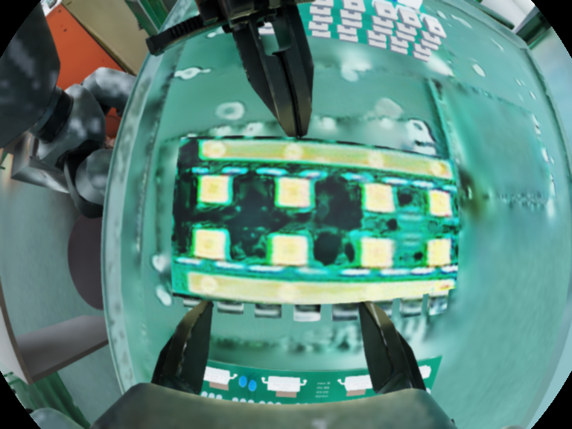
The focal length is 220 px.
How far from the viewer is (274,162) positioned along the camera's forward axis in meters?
0.120

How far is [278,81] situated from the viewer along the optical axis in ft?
0.305

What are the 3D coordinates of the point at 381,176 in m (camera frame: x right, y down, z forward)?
(0.054, -0.021, 0.118)

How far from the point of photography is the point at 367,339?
97 millimetres

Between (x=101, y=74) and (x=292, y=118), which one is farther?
(x=101, y=74)

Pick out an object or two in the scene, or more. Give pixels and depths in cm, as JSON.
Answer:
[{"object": "green circuit board", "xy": [266, 202], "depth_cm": 11.8}]

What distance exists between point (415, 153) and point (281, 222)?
0.092 metres

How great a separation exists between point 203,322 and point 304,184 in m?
0.090

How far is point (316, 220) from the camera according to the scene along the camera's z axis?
117 millimetres

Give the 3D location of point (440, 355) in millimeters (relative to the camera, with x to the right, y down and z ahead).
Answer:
(113, 103, 113)

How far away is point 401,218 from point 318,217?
4.9 centimetres

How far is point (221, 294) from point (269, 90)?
0.109 m

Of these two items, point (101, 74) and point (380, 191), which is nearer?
point (380, 191)

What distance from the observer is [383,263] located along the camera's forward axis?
0.372 feet

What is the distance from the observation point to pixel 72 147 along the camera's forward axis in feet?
0.742

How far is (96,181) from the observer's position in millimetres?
242

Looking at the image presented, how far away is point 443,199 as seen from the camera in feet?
0.381

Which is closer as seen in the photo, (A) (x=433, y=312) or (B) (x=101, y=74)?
(A) (x=433, y=312)
